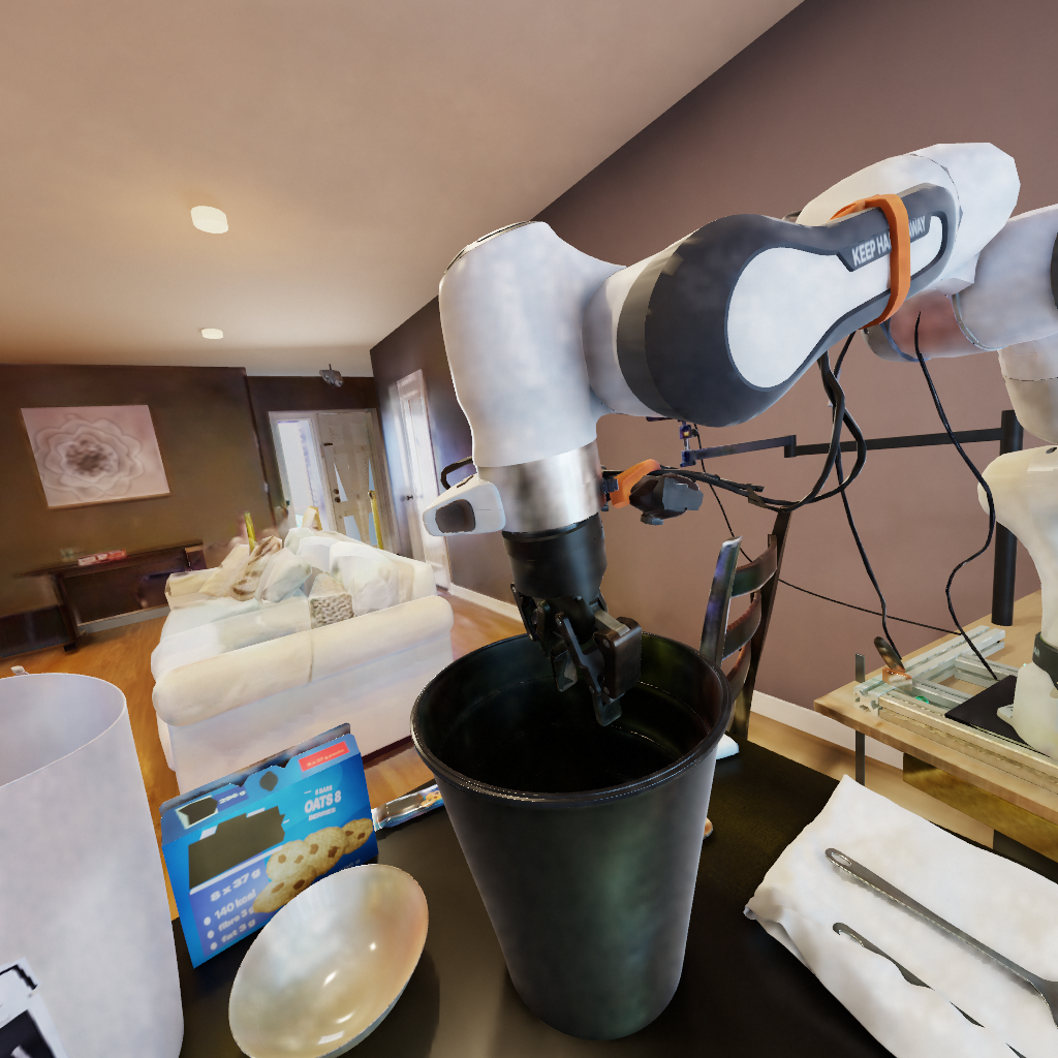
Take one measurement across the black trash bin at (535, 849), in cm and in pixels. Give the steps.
True span ~ 19.9 cm
Opposite edges: (443, 802), (700, 852)
Span in pixels = sqrt((700 - 443)**2 + (852 - 802)**2) = 262 px
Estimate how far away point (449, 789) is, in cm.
33.0
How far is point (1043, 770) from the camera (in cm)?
57.7
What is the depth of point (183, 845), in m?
0.455
